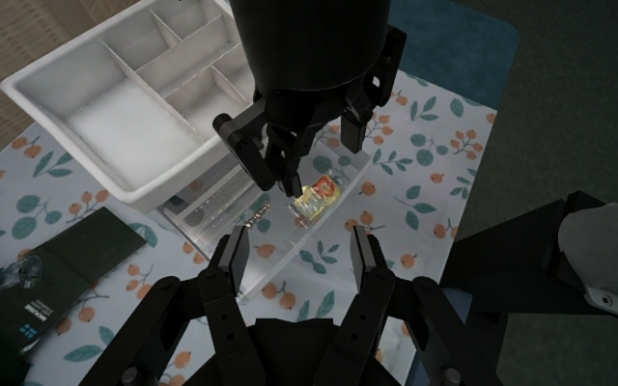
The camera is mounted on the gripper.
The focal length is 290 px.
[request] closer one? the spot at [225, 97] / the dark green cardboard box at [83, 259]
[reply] The spot at [225, 97].
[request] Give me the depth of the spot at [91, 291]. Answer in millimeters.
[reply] 422 millimeters.
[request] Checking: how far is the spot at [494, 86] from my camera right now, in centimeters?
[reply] 60.1 centimeters.
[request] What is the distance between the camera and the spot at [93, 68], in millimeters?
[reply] 292 millimeters.
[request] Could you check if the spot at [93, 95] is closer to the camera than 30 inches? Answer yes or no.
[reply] Yes.
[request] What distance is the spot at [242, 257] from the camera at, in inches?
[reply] 6.5 inches.
